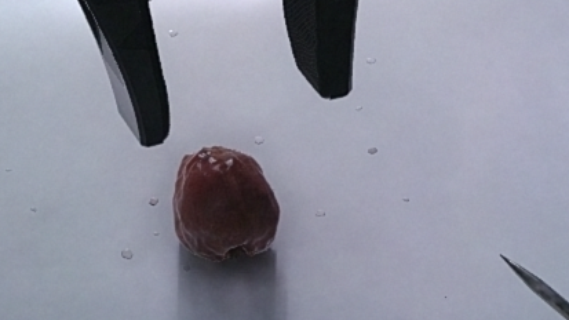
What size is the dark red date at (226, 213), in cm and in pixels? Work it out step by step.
Real size ≈ 2.6 cm
Edge pixels: (215, 146), (233, 256)
Size in the image = √((233 - 215)² + (256 - 146)²) = 111 px
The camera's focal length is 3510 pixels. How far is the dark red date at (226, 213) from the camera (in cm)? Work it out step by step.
Distance = focal length · real size / size in the image = 3510 · 2.6 / 111 = 82.2 cm
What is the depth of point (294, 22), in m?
0.752
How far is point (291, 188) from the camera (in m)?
0.801
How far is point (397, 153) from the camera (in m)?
0.808
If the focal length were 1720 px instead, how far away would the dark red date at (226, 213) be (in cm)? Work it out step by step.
Distance = focal length · real size / size in the image = 1720 · 2.6 / 111 = 40.3 cm
